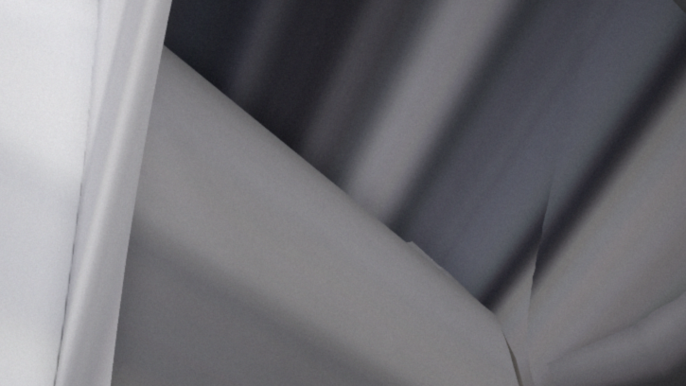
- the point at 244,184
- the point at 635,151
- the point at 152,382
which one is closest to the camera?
the point at 152,382

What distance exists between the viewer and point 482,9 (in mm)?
70

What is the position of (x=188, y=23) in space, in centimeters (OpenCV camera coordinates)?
(-1.6, -1.7, 6.5)

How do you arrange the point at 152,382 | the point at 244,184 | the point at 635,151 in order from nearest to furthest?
the point at 152,382 < the point at 244,184 < the point at 635,151

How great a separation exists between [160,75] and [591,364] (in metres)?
0.089

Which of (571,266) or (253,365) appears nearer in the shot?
(253,365)

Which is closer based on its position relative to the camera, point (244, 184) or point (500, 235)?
point (244, 184)

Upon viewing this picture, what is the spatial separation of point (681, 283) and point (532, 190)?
3.5 cm

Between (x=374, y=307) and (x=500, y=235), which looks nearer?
(x=374, y=307)

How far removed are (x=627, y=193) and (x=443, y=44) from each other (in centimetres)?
3.8

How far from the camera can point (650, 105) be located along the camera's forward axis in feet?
0.265

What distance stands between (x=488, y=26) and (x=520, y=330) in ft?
0.194

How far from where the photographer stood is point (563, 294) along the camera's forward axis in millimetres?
105

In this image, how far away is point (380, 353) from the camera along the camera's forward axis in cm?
6.3

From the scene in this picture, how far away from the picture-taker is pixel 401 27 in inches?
2.75

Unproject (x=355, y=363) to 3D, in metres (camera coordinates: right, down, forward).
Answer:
(0.001, 0.016, 0.059)

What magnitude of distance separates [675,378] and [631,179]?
0.037m

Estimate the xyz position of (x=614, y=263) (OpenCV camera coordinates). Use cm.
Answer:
(4.2, 1.1, 10.0)

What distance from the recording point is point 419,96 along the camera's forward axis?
0.076 m

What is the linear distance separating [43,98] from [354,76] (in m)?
0.034

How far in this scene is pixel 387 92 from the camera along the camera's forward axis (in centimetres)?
7.5

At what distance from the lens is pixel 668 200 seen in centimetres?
9.1

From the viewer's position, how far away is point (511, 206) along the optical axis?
0.296 feet
